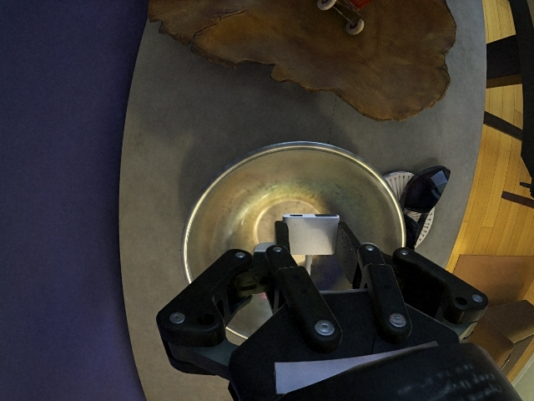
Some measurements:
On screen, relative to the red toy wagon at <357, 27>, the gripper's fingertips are lower.
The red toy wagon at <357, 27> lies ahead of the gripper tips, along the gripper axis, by 9 centimetres.
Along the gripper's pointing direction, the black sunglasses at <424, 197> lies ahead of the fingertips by 6 centimetres.
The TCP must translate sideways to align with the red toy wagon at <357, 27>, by 6 centimetres right.
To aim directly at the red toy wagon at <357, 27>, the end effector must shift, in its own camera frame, up.
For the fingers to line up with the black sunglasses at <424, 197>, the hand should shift 14 centimetres right.
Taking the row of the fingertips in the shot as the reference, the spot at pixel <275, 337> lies below it.
